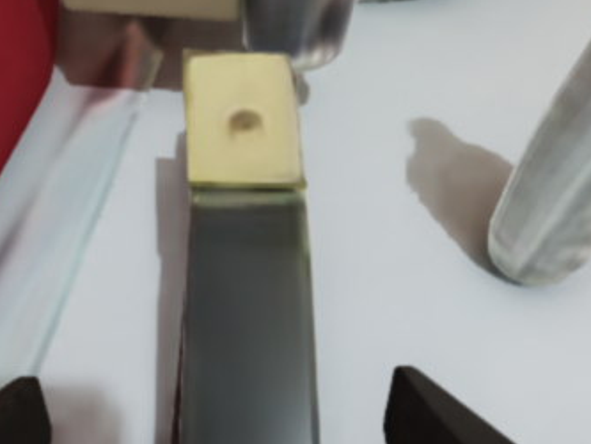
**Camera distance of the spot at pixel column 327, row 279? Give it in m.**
Approx. 0.159 meters.

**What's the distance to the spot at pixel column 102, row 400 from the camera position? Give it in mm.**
Approx. 128 millimeters.

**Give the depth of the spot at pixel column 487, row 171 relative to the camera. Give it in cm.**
Approx. 19.5 centimeters.

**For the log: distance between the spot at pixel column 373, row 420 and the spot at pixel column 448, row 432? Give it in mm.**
Approx. 74 millimeters.

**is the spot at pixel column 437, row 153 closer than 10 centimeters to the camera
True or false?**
False.

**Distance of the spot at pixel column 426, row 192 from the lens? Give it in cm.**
Approx. 18.6 centimeters.

